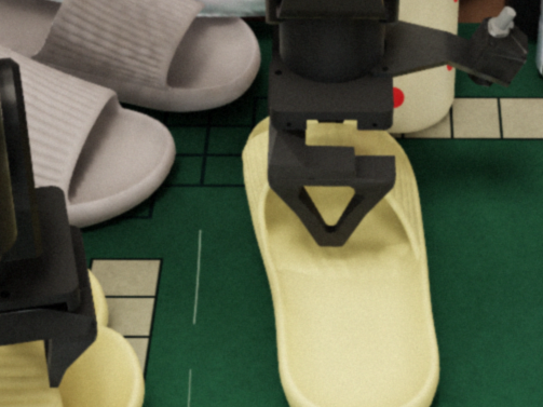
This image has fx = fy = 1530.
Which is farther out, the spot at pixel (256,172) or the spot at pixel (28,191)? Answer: spot at pixel (256,172)
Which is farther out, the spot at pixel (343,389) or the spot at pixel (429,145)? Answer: spot at pixel (429,145)
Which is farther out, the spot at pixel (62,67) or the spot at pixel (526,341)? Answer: spot at pixel (62,67)
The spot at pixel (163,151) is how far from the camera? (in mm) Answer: 953
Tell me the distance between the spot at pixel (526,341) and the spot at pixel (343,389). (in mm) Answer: 114
